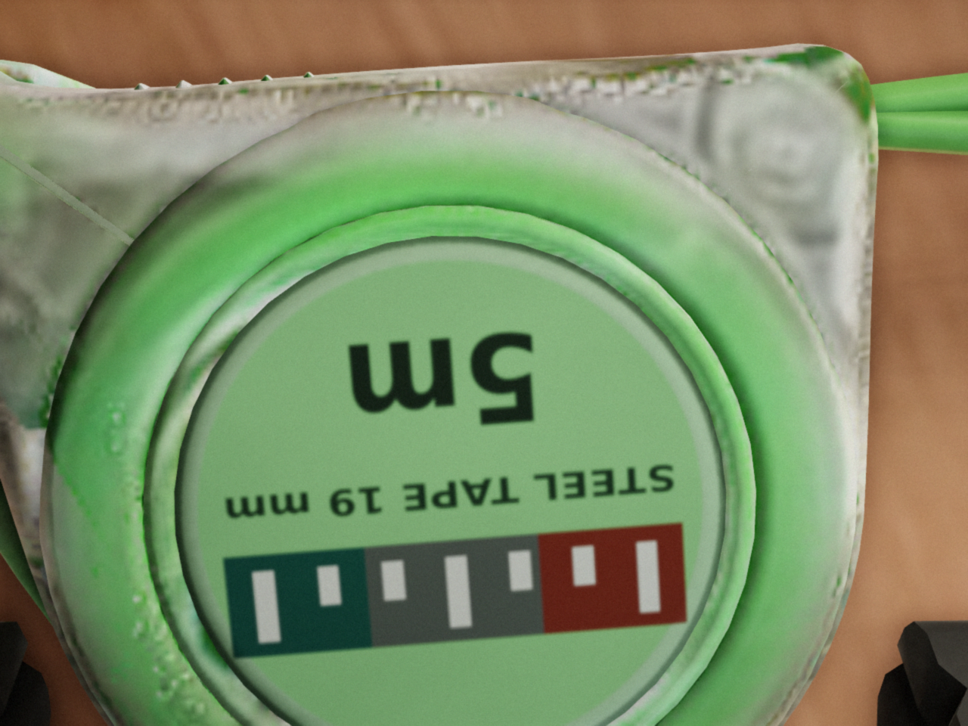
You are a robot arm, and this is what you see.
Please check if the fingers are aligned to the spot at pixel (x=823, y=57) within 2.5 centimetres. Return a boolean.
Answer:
false
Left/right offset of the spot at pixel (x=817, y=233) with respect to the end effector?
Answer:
Probably 2.6 centimetres right.
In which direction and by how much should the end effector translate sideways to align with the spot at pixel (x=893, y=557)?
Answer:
I'd say 4.4 centimetres right.
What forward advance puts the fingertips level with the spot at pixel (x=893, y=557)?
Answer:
About 1.3 centimetres.
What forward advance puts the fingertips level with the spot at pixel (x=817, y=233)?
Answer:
Roughly 0.6 centimetres.
